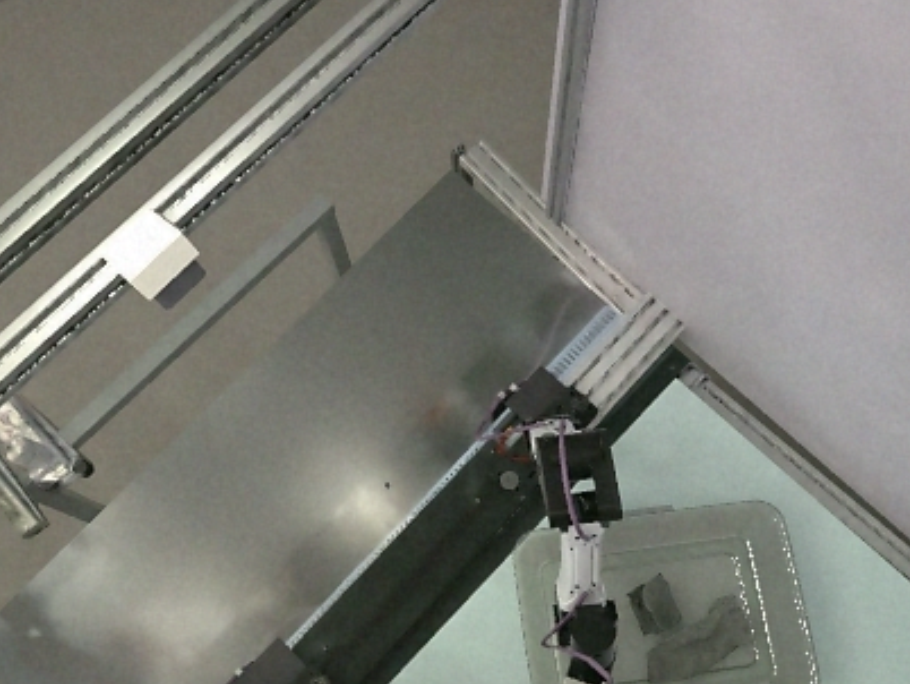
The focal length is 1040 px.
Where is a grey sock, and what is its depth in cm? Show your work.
Position in the image: (718, 630)
Opposite edges: (647, 672), (744, 614)
Span in pixels = √((744 - 647)² + (672 - 614)²) = 113 px
Actual span ≈ 17.6 cm
Distance = focal length × actual span / span in pixels = 1040 × 17.6 / 113 = 162.0 cm
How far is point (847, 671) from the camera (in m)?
1.618
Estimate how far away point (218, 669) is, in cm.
163.8
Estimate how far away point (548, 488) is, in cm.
129.5
